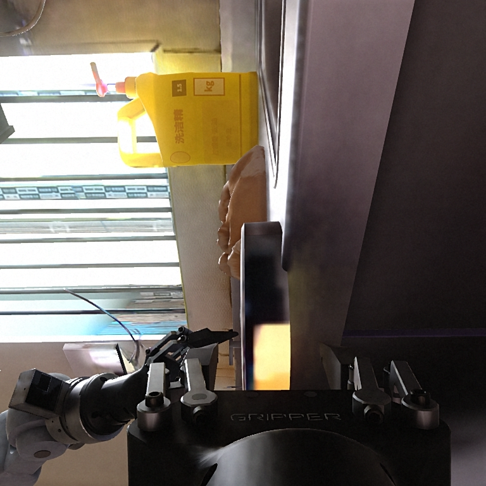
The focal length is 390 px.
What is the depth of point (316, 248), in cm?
23.1
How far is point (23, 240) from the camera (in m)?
1.013
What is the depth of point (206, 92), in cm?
60.4
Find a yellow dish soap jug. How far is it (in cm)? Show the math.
Location: (184, 131)
Opposite edges: (117, 115), (259, 115)
Apparent span = 259 - 117 = 142 px
Physical span ~ 22.5 cm
Depth = focal length * physical span / apparent span = 390 * 22.5 / 142 = 61.8 cm
